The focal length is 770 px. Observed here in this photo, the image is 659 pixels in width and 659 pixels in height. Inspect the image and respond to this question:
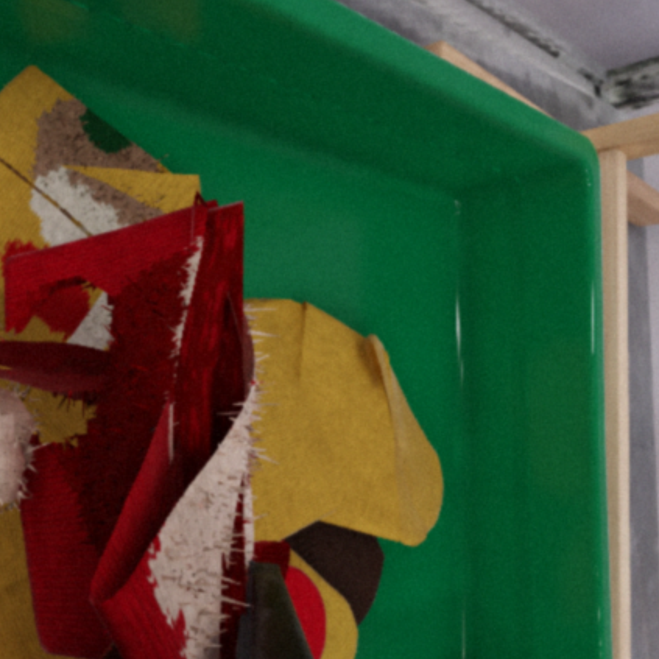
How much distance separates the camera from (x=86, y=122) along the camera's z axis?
199 mm

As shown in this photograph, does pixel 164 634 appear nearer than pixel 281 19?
Yes

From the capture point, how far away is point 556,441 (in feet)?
1.036

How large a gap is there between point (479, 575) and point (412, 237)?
14.7 centimetres

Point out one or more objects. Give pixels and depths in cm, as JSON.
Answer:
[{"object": "red sock", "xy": [158, 483], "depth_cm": 9.4}]

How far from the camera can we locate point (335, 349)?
0.266 meters

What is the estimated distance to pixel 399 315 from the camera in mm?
315

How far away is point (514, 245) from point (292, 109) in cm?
13.1

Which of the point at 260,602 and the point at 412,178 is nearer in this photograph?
the point at 260,602

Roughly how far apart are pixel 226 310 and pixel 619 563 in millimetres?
309

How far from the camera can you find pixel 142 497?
0.088m

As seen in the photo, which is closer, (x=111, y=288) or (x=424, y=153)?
(x=111, y=288)

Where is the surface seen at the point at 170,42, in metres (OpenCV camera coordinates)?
(-0.040, -0.073, 0.194)

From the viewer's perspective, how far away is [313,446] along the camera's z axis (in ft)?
0.793

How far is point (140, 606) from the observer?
0.248 feet

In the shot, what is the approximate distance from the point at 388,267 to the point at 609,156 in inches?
5.82

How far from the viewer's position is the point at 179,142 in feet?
0.769

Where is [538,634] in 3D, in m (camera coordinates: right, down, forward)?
(0.084, 0.123, 0.316)
